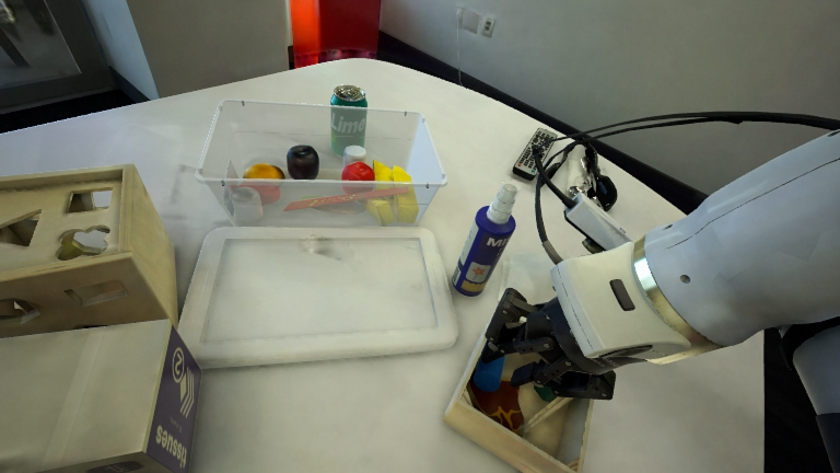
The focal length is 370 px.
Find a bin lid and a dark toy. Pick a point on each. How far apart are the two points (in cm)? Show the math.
Bin lid: pixel (400, 303), depth ~ 49.5 cm
Dark toy: pixel (300, 157), depth ~ 59.4 cm
Difference across the image ~ 27.8 cm
Depth difference = 59.4 - 49.5 = 9.9 cm
Total distance = sqrt(difference across the image**2 + depth difference**2) = sqrt(27.8**2 + 9.9**2) = 29.5 cm
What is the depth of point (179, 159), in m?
0.625
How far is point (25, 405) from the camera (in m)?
0.261
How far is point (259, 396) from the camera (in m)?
0.396
